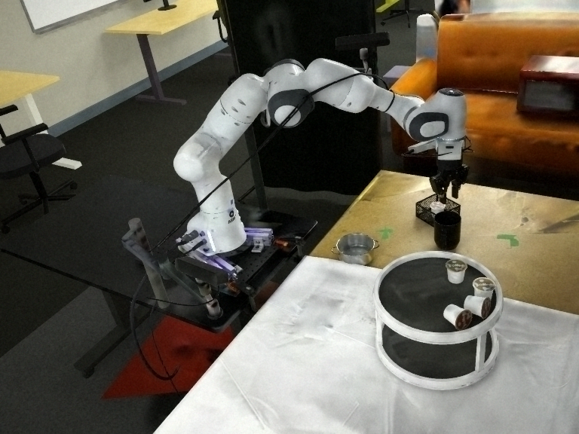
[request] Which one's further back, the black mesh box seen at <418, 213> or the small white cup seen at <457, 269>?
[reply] the black mesh box
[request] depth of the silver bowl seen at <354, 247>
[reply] 1.79 m
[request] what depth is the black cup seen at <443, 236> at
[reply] 1.64 m
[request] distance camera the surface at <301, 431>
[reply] 1.24 m
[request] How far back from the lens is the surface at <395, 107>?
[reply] 1.57 m
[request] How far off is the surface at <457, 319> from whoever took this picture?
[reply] 1.18 m
